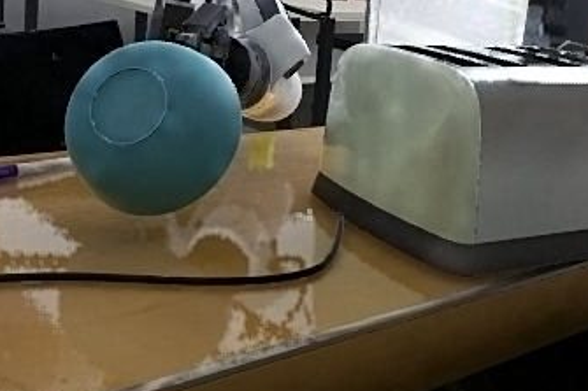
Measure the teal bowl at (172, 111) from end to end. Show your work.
Real size ≈ 16.3 cm
Opposite edges: (89, 190), (216, 63)
Size in pixels = √((216 − 89)² + (190 − 63)²) = 180 px
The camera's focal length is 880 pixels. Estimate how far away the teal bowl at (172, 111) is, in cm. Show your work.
Depth = focal length × real size / size in pixels = 880 × 16.3 / 180 = 79.7 cm
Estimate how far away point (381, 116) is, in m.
0.86
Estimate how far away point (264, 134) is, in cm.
124.3
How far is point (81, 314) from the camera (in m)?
0.64
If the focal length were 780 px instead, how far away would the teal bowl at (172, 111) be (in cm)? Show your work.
Depth = focal length × real size / size in pixels = 780 × 16.3 / 180 = 70.6 cm
